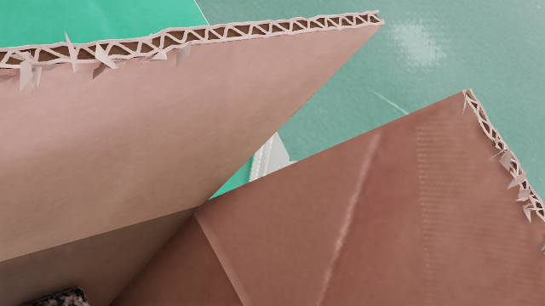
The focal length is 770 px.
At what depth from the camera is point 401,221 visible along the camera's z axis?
0.267m

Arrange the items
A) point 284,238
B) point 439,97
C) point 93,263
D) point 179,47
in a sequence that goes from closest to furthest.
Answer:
point 179,47
point 284,238
point 93,263
point 439,97

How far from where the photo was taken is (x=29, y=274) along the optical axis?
303 mm

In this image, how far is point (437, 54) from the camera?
83.50 inches

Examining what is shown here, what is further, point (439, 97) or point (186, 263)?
point (439, 97)

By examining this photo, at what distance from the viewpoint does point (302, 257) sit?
300 millimetres

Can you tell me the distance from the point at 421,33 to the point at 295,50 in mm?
1974

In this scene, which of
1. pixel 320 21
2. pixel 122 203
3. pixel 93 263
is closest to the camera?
pixel 320 21

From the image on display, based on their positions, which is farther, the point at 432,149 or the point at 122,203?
the point at 122,203

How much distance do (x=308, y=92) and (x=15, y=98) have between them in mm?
119

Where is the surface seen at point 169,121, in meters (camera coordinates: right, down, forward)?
(-0.031, -0.010, 0.234)

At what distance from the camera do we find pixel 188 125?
0.244m

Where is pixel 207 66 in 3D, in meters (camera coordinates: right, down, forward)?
(-0.018, -0.023, 0.210)

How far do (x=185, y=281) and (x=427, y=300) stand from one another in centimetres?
13.0

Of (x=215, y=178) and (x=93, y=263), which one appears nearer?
(x=215, y=178)

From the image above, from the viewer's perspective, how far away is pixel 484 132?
240mm

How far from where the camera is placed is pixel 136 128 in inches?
8.92

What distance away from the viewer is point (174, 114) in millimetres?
231

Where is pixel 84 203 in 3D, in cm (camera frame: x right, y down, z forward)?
(-6.4, 1.7, 26.3)

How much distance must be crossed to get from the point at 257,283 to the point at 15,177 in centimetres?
13.1

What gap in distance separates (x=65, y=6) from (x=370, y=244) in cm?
26.0

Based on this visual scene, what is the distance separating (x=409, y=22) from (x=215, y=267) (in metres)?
1.892

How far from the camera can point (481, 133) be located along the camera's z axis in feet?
0.795
